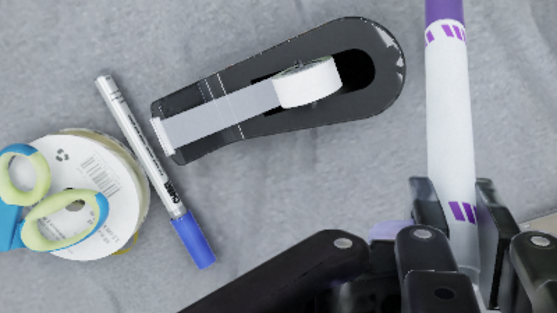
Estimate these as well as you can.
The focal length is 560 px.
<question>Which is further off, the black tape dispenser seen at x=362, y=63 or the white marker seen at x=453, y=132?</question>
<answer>The black tape dispenser.</answer>
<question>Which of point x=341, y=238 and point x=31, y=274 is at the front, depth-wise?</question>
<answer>Point x=341, y=238.</answer>
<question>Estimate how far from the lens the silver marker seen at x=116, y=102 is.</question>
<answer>~16.1 inches.</answer>
